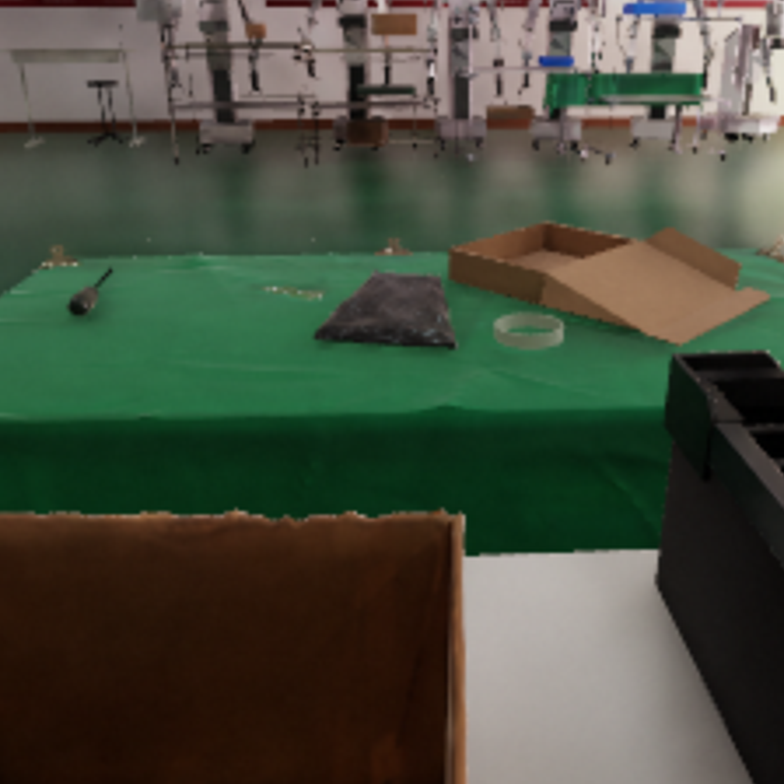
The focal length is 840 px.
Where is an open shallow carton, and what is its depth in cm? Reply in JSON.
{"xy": [680, 285], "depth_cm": 118.5}
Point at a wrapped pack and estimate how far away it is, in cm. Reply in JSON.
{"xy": [411, 320], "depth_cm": 107.2}
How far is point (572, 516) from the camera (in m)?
0.909
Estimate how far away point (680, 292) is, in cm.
116.7
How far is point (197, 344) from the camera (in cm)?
103.2
